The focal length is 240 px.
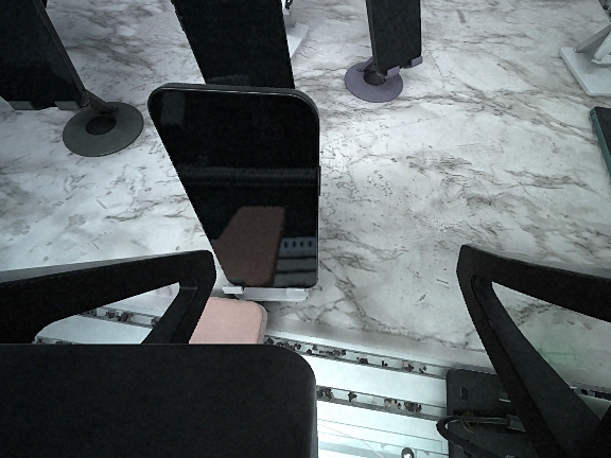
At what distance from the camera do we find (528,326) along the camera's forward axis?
203mm

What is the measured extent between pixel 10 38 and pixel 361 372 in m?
0.398

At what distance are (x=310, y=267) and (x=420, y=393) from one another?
14.3 cm

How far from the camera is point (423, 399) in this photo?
0.190 metres

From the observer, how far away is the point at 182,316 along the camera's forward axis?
8.6 centimetres

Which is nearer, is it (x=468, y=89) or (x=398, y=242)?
(x=398, y=242)

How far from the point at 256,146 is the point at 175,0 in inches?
5.42

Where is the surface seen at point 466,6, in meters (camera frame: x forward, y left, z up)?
(0.418, -0.306, 0.414)

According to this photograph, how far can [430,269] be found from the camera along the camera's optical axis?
230 millimetres

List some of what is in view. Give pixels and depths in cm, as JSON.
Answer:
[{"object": "purple round phone stand", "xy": [362, 83], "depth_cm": 33.2}, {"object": "black phone", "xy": [252, 177], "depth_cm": 12.7}]

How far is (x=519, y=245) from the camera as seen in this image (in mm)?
233

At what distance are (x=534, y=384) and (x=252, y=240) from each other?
143 mm

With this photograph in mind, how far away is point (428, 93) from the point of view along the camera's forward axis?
33.0 cm

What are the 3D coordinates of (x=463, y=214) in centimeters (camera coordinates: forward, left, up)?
(25.1, -18.0, 1.6)

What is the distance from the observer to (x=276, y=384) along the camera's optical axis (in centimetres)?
1.8

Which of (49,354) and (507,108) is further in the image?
(507,108)

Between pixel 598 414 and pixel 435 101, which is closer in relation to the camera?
pixel 598 414

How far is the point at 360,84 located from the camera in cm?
33.1
